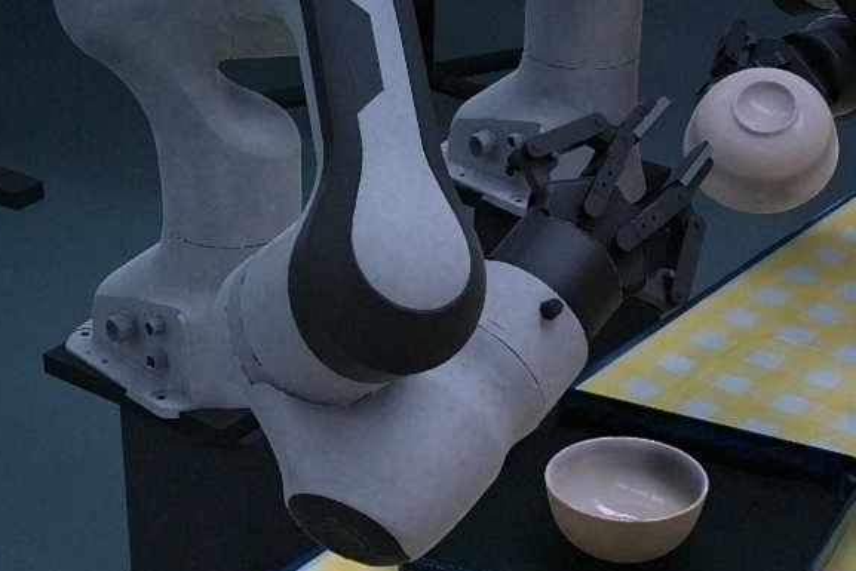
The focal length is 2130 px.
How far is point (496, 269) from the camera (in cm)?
117.1
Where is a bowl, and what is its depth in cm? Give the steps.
Position in the image: (776, 114)
Edge pixels: (683, 140), (837, 140)
Apparent size = 837 - 683 = 154 px
Physical size ~ 11.5 cm
Distance = focal length * physical size / apparent size = 2130 * 11.5 / 154 = 159.1 cm
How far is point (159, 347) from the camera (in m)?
1.730
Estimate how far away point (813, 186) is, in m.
1.608
